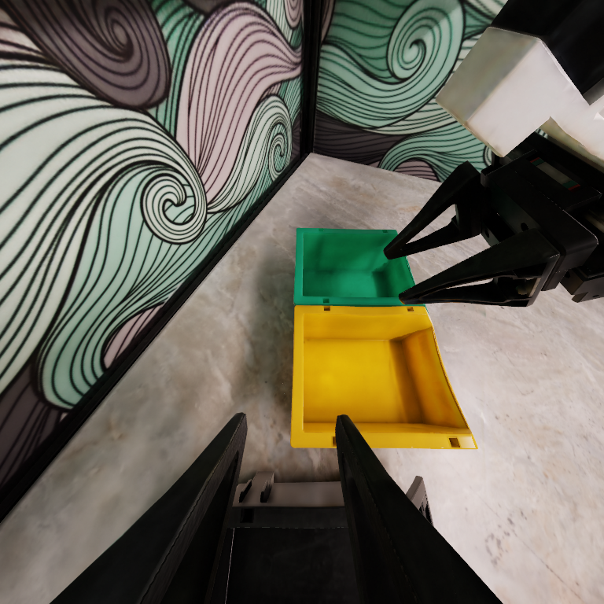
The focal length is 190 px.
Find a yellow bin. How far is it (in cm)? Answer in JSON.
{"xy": [348, 345], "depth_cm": 25.2}
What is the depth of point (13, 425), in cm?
18.4
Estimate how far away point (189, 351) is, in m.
0.244
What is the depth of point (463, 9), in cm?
32.8
